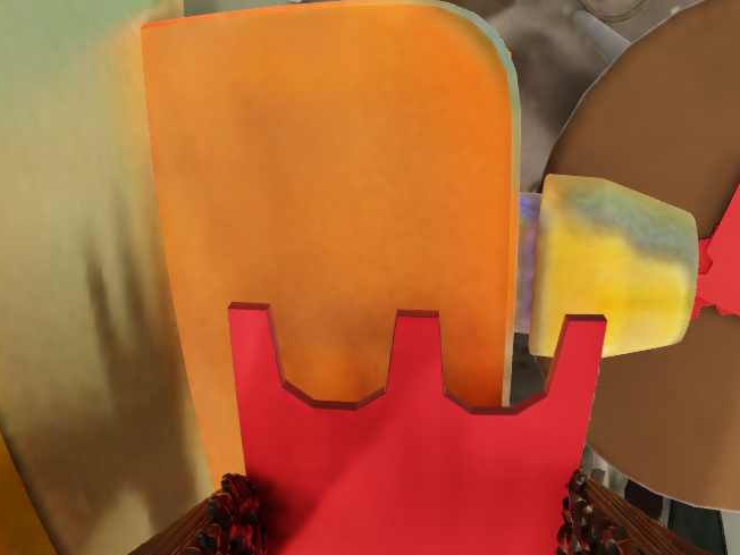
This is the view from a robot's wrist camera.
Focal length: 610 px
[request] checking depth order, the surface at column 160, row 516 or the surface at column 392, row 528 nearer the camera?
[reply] I'd say the surface at column 392, row 528.
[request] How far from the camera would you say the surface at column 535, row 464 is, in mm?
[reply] 83 mm or so.
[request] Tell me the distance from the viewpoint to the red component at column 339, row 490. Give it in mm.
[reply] It's roughly 87 mm from the lens.
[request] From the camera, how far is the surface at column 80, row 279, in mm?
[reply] The surface at column 80, row 279 sits about 91 mm away.
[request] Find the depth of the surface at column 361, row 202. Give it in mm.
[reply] Somewhere near 95 mm.
